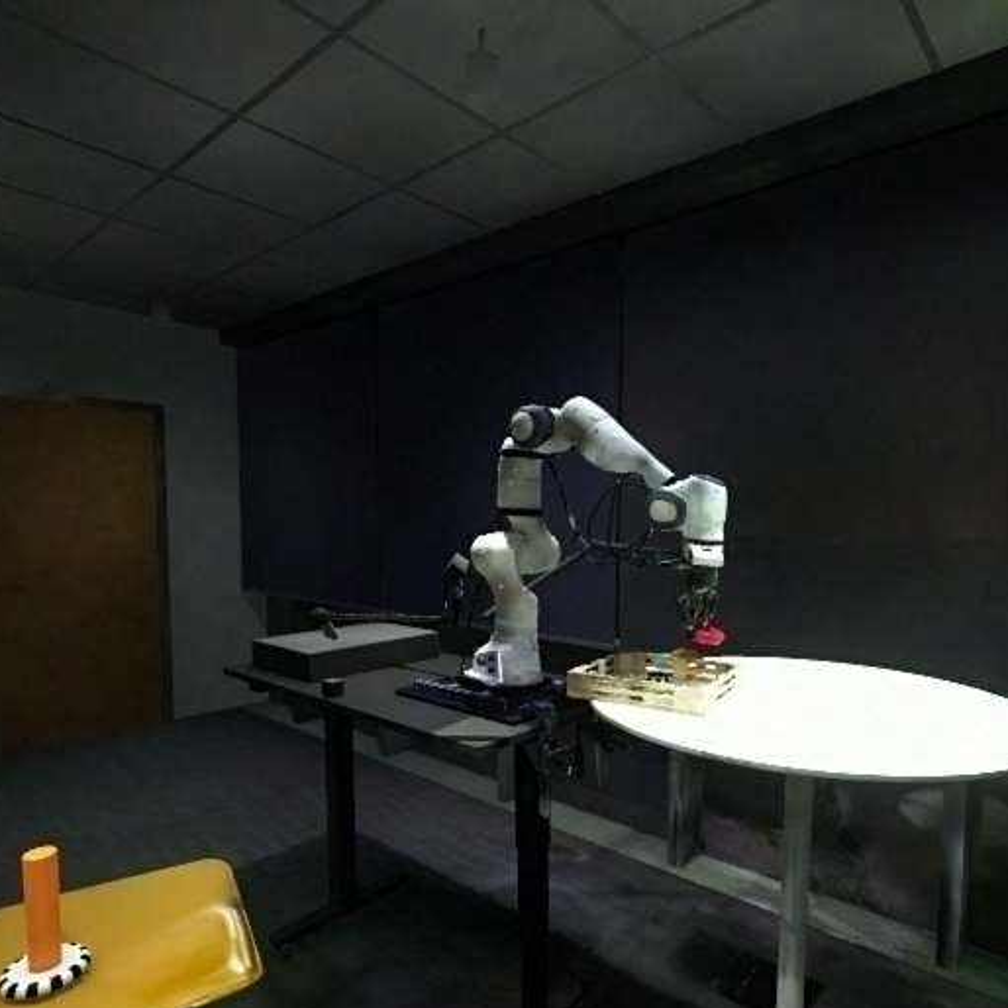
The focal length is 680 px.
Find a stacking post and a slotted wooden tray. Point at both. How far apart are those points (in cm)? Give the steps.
Stacking post: pixel (42, 863), depth ≈ 96.0 cm
Slotted wooden tray: pixel (697, 691), depth ≈ 128.8 cm
Offset in the image plane ≈ 100.0 cm
Depth offset = 128.8 - 96.0 = 32.8 cm
Straight-line distance = √(offset in the image plane² + depth offset²) = √(100.0² + 32.8²) = 105.2 cm
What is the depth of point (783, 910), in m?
1.473
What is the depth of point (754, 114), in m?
2.182
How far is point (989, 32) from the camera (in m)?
1.804
